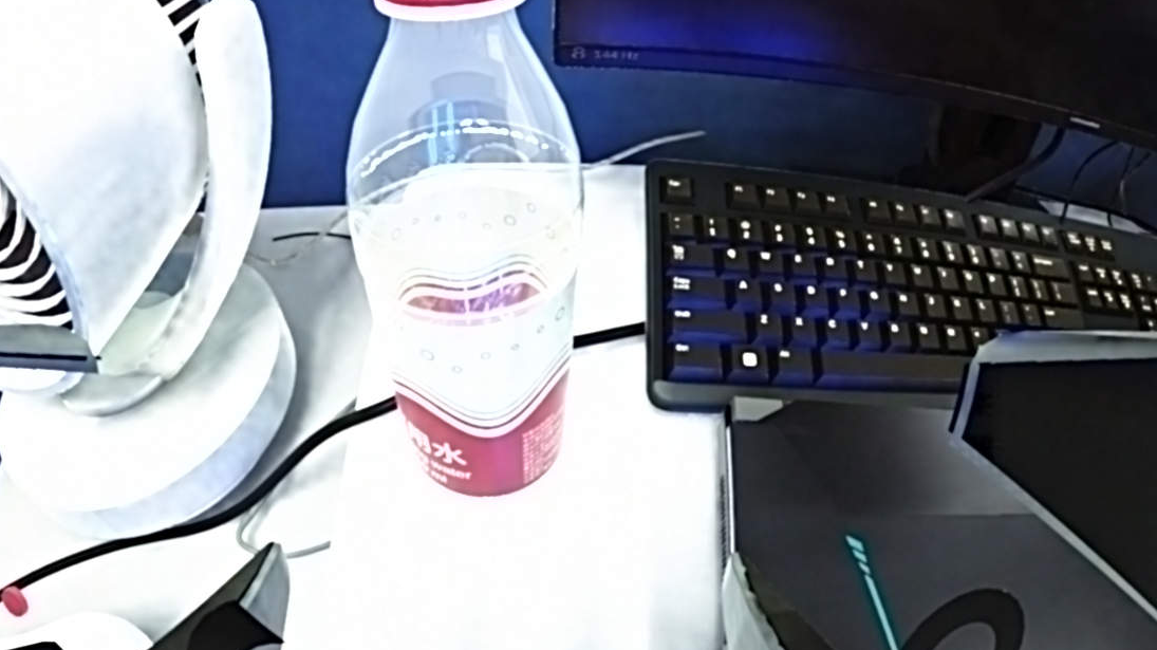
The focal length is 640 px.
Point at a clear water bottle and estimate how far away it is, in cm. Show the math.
Position in the image: (480, 301)
Edges: (360, 267), (579, 250)
Size in pixels = √((579 − 360)² + (267 − 250)²) = 220 px
Actual size ≈ 5.8 cm
Depth = focal length × actual size / size in pixels = 640 × 5.8 / 220 = 16.9 cm
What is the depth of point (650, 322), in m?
0.313
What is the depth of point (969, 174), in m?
0.375
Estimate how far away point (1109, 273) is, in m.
0.321
